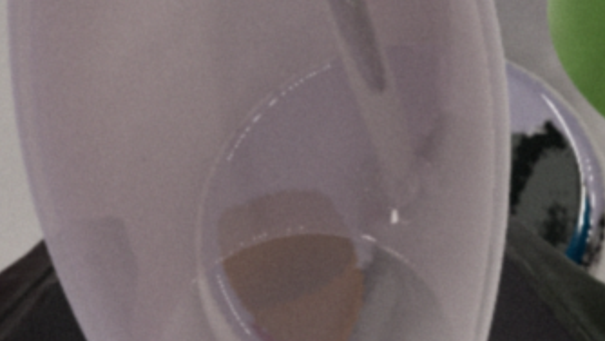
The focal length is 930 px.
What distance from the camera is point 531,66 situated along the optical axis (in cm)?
36.3

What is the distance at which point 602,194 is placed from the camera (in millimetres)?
302

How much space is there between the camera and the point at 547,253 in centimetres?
11.9

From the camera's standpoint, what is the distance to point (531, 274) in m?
0.110

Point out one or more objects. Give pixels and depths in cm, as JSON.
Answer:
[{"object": "clear champagne flute", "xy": [221, 242], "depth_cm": 7.7}]
